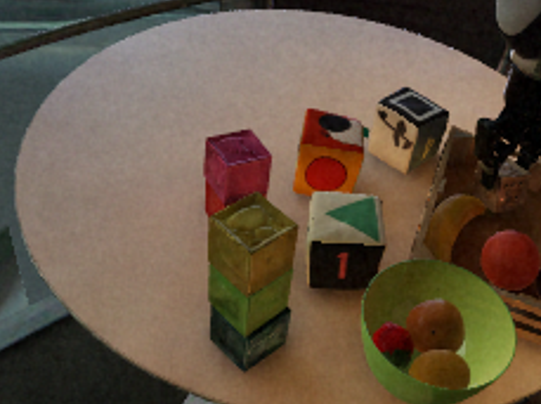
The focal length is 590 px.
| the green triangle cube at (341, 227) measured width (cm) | 8.1 |
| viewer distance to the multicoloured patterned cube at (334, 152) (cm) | 69.6 |
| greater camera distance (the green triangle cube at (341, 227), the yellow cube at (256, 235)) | green triangle cube |
